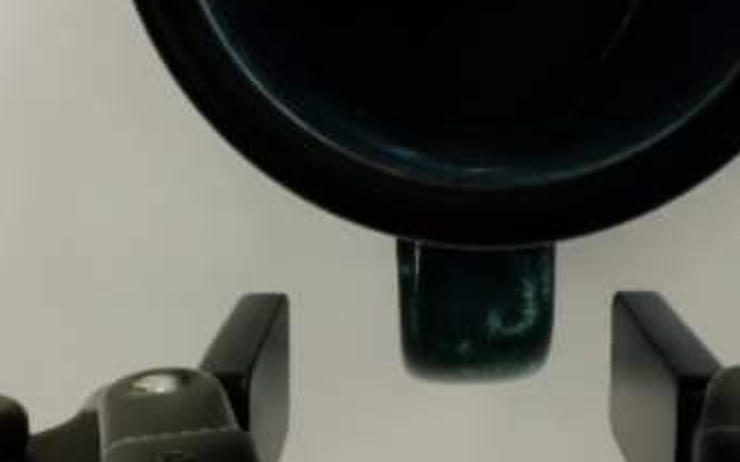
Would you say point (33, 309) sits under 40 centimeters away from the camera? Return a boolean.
true

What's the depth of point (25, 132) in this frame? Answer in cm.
The depth is 23.3 centimeters.

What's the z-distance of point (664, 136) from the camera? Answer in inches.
Maybe 5.3 inches.

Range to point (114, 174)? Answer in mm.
It's about 234 millimeters away.

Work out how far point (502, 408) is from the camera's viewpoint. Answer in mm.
About 240 millimeters.

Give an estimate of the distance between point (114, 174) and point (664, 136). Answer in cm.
I'd say 14.2 centimeters.

